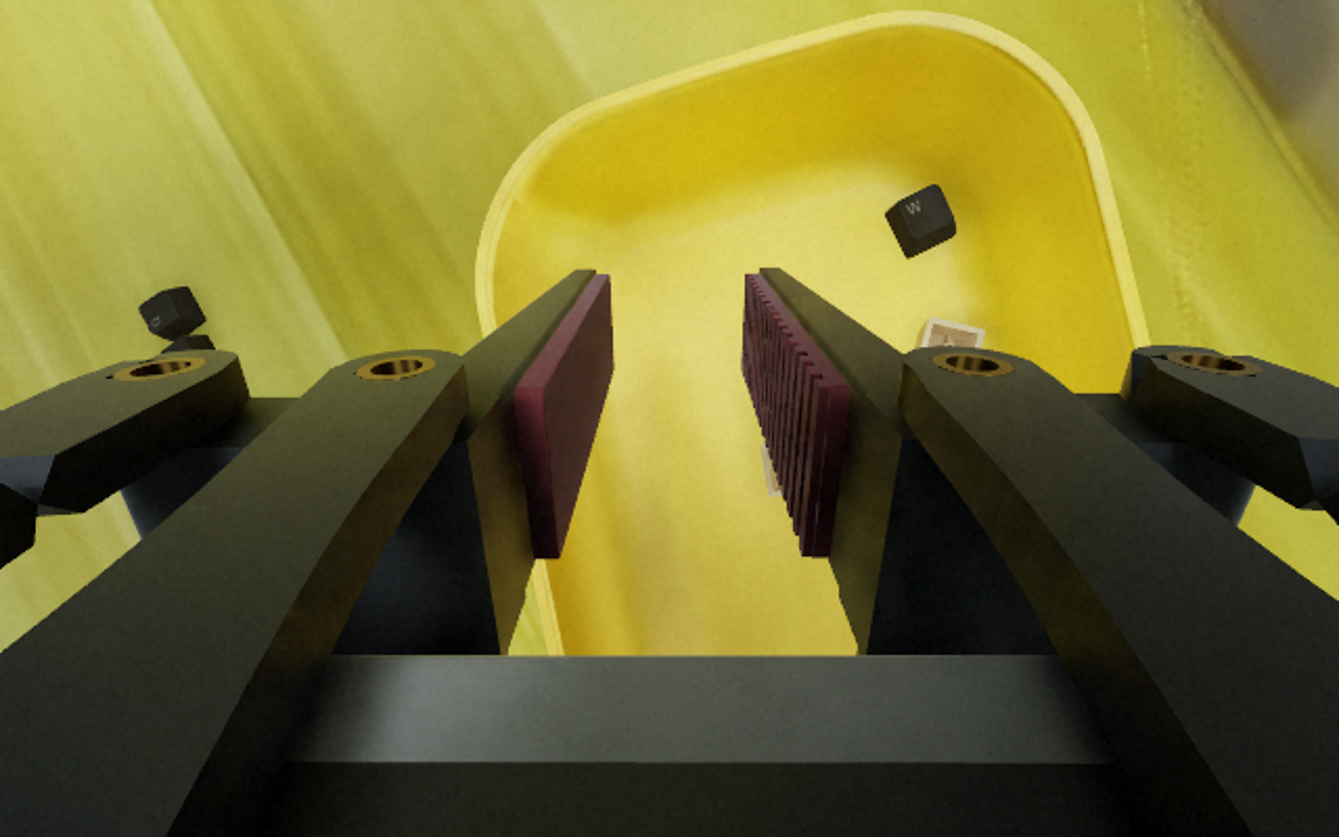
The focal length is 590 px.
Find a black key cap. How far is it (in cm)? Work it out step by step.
Position in the image: (923, 231)
Edge pixels: (908, 194), (934, 246)
Size in pixels = sqrt((934 - 908)^2 + (246 - 194)^2) = 58 px
Actual size ≈ 1.9 cm
Depth = focal length * actual size / size in pixels = 590 * 1.9 / 58 = 19.3 cm
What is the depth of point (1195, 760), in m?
0.017
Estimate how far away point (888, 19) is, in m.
0.144
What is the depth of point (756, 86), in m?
0.158
